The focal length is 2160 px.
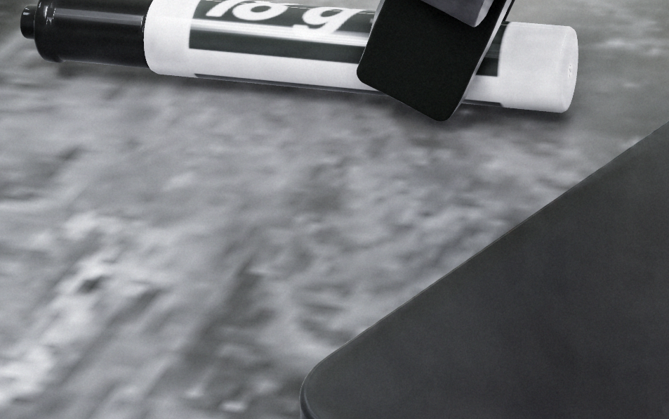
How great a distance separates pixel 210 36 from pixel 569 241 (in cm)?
13.9

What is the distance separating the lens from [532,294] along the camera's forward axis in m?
0.329

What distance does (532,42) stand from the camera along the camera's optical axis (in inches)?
17.33

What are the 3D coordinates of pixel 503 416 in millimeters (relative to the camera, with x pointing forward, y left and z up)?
(300, -23, -29)

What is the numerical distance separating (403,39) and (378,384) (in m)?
0.142

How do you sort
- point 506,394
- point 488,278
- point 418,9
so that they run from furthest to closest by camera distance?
point 418,9 > point 488,278 > point 506,394

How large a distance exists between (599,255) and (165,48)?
0.153 metres

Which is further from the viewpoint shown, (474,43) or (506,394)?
(474,43)

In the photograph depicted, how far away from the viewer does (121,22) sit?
0.466 m

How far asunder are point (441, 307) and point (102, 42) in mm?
165

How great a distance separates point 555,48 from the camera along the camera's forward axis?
0.438m

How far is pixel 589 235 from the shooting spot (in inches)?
13.54

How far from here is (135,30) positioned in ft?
1.526

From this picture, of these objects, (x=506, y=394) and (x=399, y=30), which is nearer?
(x=506, y=394)

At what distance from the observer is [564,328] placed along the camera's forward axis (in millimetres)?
319

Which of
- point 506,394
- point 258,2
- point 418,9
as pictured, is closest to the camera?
point 506,394

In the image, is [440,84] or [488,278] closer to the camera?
[488,278]

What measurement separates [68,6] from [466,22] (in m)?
0.098

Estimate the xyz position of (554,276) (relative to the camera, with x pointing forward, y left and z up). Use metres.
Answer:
(0.333, -0.034, -0.010)

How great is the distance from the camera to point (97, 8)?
0.469 metres

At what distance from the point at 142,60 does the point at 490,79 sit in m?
0.078

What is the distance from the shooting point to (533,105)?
444mm

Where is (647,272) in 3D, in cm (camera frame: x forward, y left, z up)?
(33.3, -4.8, -1.0)
